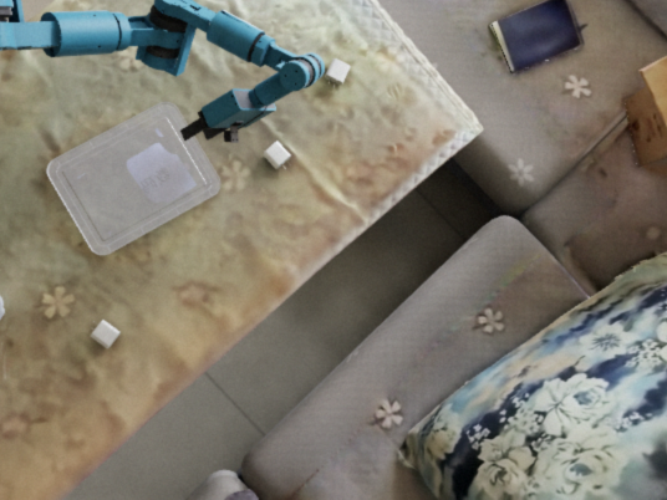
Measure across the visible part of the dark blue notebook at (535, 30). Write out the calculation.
True span: about 14.5 cm
Endpoints: (527, 8), (547, 59)
Span in pixels = sqrt((547 - 527)^2 + (59 - 8)^2) = 55 px
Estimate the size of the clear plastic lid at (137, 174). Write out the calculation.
True span: about 30.4 cm
Endpoints: (69, 212), (197, 141)
Span in pixels = sqrt((197 - 69)^2 + (212 - 141)^2) = 146 px
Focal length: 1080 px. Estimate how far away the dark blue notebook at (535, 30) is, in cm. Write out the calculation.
Depth = focal length * true span / span in pixels = 1080 * 14.5 / 55 = 284.7 cm
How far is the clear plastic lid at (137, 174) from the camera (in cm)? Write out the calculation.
Depth = focal length * true span / span in pixels = 1080 * 30.4 / 146 = 224.9 cm
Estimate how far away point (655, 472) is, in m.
2.238
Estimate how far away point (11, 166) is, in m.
2.240
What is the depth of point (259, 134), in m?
2.335
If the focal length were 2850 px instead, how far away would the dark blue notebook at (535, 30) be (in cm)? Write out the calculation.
Depth = focal length * true span / span in pixels = 2850 * 14.5 / 55 = 751.4 cm
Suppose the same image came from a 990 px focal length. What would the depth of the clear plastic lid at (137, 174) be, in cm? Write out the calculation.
Depth = focal length * true span / span in pixels = 990 * 30.4 / 146 = 206.1 cm
